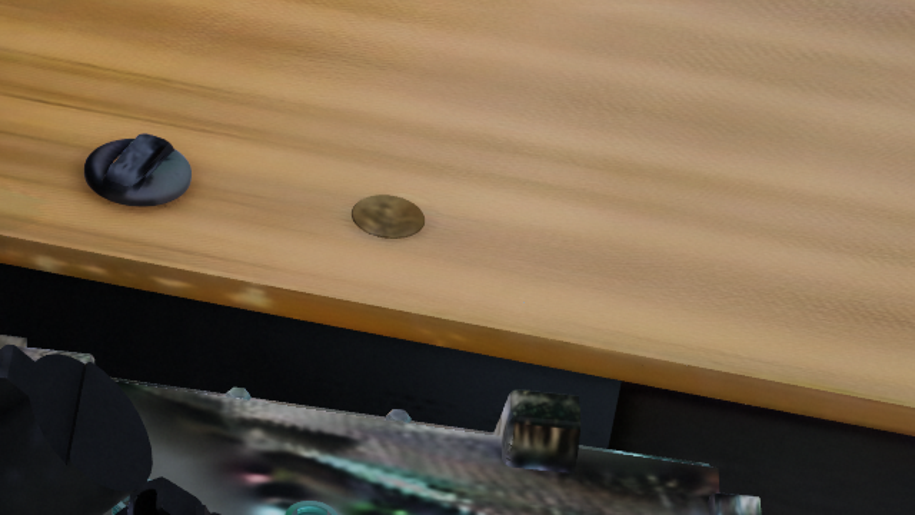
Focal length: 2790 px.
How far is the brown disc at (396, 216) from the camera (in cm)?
194.9
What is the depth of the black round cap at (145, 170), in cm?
196.9
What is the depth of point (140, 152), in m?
1.906
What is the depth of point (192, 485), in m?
1.344
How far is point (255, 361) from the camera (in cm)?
190.2
